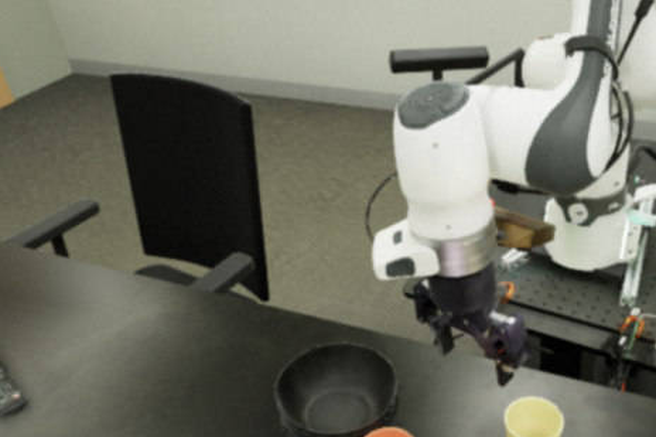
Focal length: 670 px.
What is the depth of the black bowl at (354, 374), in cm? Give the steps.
Actual size: about 17.2 cm
Opposite edges: (274, 396), (398, 384)
Size in the image = sqrt((398 - 274)^2 + (396 - 384)^2) = 125 px
Distance from the camera = focal length * actual size / size in the image = 670 * 17.2 / 125 = 92.2 cm
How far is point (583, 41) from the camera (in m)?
0.630
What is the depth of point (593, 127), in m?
0.618
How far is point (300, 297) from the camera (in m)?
2.411
